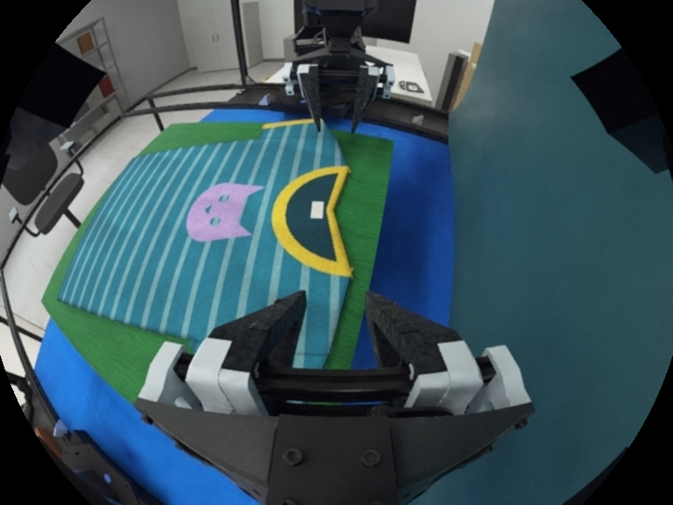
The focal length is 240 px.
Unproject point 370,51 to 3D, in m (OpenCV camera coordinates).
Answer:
(0.214, -1.276, 1.157)

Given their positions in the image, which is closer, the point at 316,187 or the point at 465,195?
the point at 316,187

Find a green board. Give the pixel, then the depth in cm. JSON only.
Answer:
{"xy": [366, 208], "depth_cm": 26.0}

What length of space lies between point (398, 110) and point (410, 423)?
73.8 centimetres

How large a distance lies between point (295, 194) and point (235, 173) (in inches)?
3.69

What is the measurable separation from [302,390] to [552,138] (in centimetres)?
29.8

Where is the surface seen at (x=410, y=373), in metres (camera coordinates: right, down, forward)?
(0.028, 0.045, 0.080)

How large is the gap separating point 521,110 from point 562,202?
172 mm

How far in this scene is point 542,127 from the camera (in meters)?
0.174

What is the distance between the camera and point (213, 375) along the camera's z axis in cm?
6.7

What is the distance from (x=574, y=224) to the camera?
0.128 metres

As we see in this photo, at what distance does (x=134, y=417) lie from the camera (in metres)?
0.191

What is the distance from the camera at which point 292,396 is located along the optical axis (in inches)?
3.05

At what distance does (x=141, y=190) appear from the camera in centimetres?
26.7

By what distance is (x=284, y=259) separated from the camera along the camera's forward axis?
21.7 cm

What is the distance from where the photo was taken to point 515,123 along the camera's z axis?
0.238 m

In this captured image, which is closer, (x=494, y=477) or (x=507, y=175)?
(x=494, y=477)

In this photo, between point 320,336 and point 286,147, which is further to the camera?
point 286,147
